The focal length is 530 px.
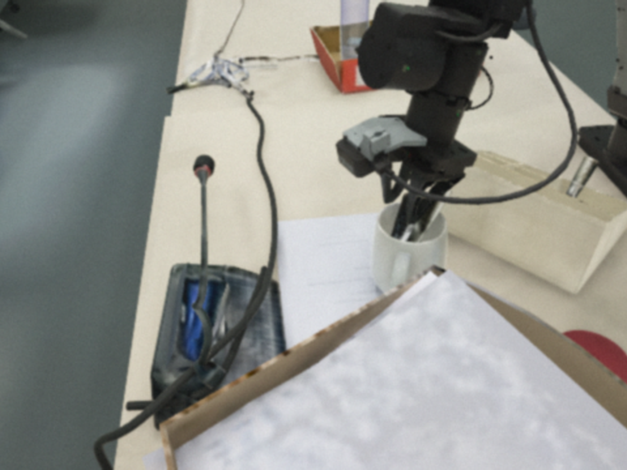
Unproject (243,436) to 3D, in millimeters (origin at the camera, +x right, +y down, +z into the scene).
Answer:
(-43, 125, 333)

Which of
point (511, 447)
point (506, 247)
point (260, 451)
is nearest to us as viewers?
point (511, 447)

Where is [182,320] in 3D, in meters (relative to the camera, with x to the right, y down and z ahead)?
(-0.138, 0.090, 0.573)

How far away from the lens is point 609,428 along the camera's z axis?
27.7cm

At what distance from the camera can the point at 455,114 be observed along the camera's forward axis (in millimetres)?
526

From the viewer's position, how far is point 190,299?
23.86 inches

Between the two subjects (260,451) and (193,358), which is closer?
(260,451)

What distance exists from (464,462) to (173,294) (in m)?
0.420

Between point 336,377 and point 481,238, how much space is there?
1.429ft

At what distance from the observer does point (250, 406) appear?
13.68 inches

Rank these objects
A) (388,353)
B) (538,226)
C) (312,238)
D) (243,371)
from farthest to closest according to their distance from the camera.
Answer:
(312,238) > (538,226) > (243,371) > (388,353)

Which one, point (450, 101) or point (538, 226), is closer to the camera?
point (450, 101)

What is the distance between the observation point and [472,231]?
0.723 meters

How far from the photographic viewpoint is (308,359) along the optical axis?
364 mm

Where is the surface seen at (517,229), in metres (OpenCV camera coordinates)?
(0.262, -0.008, 0.665)

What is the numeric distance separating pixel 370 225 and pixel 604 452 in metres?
0.524

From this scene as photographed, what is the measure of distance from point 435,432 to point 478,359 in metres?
0.053

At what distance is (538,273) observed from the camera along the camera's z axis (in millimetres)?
678

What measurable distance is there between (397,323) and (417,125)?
0.252m

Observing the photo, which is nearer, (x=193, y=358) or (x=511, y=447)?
(x=511, y=447)

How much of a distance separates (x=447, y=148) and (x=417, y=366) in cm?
28.6

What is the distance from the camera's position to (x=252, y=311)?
23.70 inches

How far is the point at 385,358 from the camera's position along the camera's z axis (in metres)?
0.347
